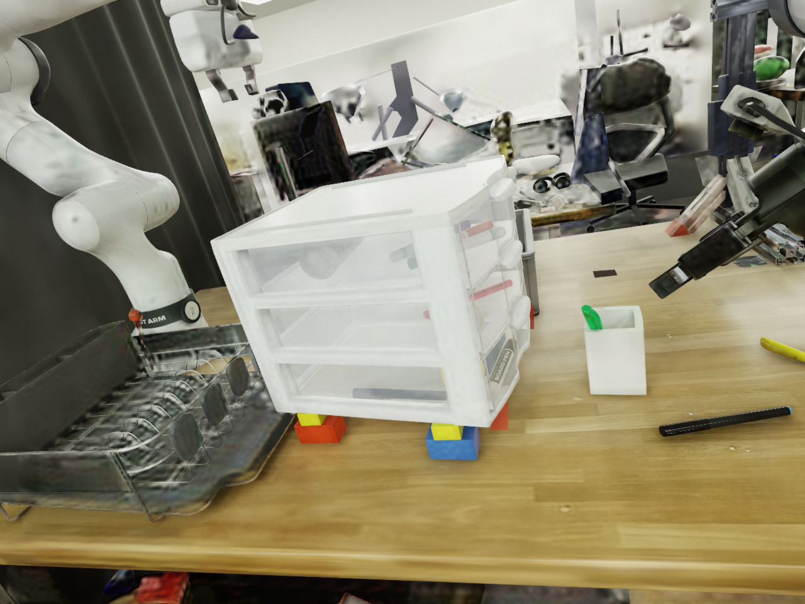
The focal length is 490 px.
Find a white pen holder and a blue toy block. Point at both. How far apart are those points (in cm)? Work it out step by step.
White pen holder: pixel (619, 349), depth ≈ 60.8 cm
Blue toy block: pixel (449, 440), depth ≈ 58.6 cm
Difference in the image plane ≈ 23.7 cm
Depth difference = 60.8 - 58.6 = 2.2 cm
Straight-line distance = sqrt(difference in the image plane^2 + depth difference^2) = sqrt(23.7^2 + 2.2^2) = 23.8 cm
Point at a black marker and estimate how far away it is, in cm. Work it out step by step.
Pixel: (757, 413)
Edge pixels: (710, 423), (792, 409)
Size in the image = sqrt((792 - 710)^2 + (423 - 409)^2) = 83 px
Physical size ≈ 8.9 cm
Distance from the camera = focal length * physical size / size in the image = 490 * 8.9 / 83 = 52.5 cm
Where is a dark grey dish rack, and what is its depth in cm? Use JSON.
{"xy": [69, 408], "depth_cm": 76.8}
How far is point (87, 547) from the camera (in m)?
0.61
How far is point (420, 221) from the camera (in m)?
0.48
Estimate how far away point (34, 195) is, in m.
1.11
